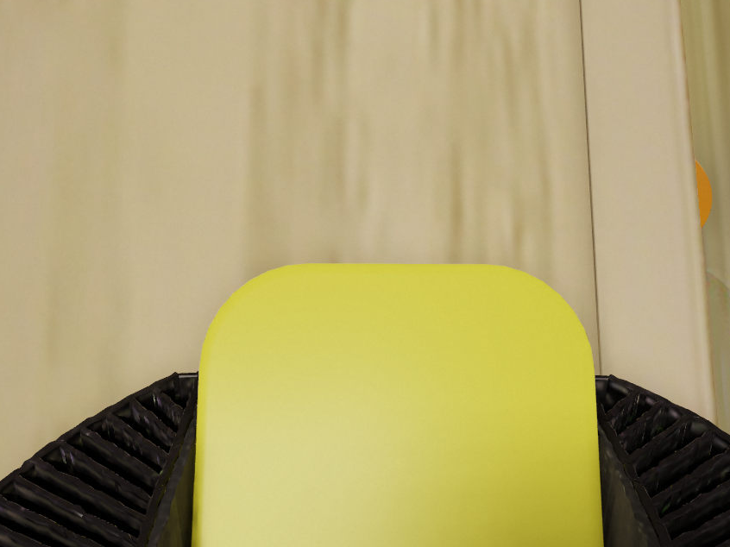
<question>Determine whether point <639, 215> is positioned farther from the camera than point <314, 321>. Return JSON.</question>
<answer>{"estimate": true}</answer>
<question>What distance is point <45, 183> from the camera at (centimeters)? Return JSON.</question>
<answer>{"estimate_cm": 17.4}</answer>
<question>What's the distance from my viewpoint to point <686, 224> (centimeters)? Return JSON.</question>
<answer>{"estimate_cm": 17.1}</answer>
